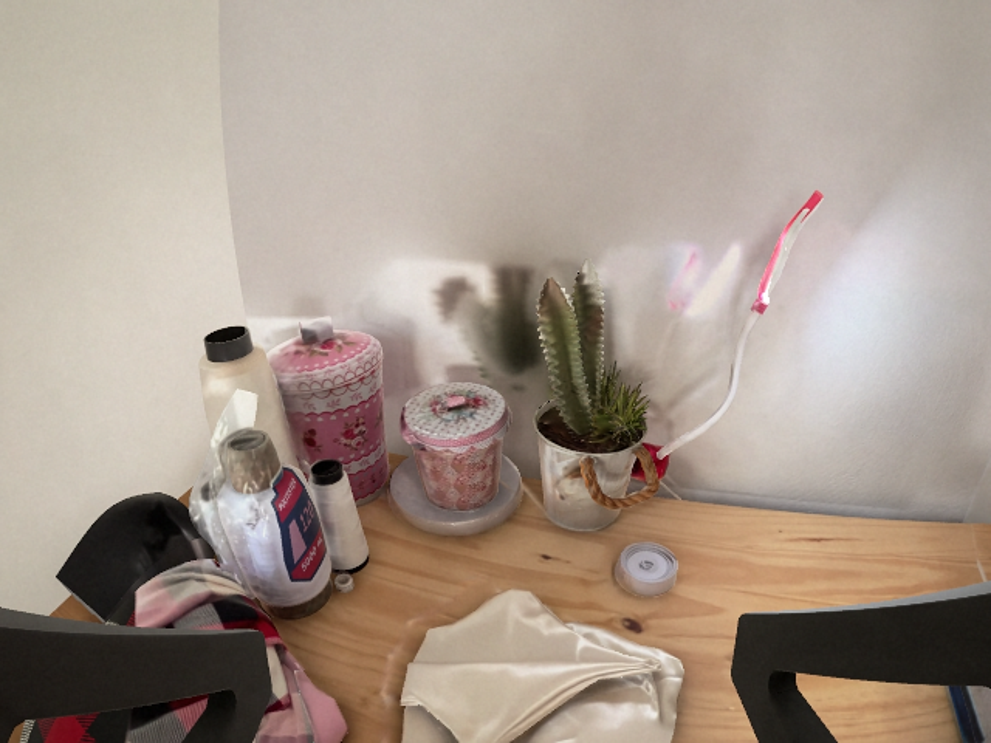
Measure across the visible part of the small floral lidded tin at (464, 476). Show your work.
Physical size ≈ 8.4 cm
Edge pixels: (421, 481), (499, 473)
Apparent size = √((499 − 421)² + (481 − 473)²) = 78 px
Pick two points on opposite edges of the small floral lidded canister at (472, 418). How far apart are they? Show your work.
Physical size ≈ 11.6 cm
Edge pixels: (399, 418), (512, 418)
Apparent size = 512 − 399 = 113 px
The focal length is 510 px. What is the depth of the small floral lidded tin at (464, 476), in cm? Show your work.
Depth = focal length × physical size / apparent size = 510 × 8.4 / 78 = 54.9 cm
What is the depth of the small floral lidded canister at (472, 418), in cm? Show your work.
Depth = focal length × physical size / apparent size = 510 × 11.6 / 113 = 52.4 cm
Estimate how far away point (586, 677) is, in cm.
32.9
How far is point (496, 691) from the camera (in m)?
0.325
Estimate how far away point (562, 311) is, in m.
0.417
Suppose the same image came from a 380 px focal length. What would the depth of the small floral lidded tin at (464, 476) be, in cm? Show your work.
Depth = focal length × physical size / apparent size = 380 × 8.4 / 78 = 40.9 cm
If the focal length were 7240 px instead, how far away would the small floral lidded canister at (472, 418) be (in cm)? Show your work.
Depth = focal length × physical size / apparent size = 7240 × 11.6 / 113 = 743.2 cm
